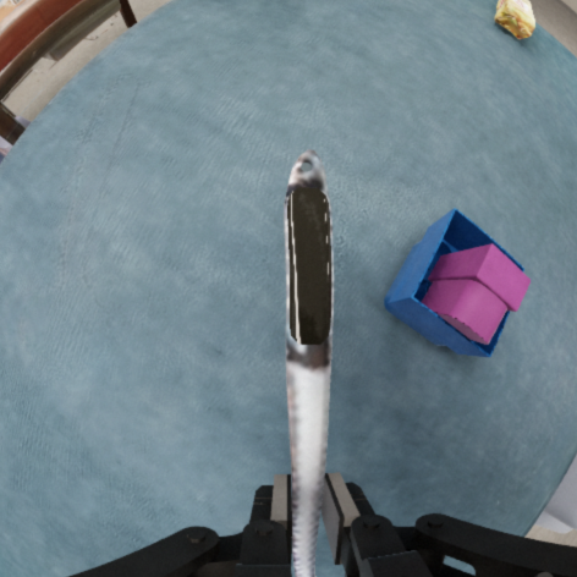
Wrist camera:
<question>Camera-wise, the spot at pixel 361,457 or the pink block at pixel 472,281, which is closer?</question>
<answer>the pink block at pixel 472,281</answer>
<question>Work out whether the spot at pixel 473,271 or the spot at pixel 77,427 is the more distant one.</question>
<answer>the spot at pixel 77,427</answer>
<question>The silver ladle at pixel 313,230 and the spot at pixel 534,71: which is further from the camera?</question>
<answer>the spot at pixel 534,71</answer>
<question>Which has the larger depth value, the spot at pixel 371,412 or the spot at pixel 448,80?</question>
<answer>the spot at pixel 448,80</answer>
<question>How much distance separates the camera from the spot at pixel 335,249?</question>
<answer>20.5 cm</answer>
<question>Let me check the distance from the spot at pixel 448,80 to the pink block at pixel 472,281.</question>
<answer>25.9 cm</answer>
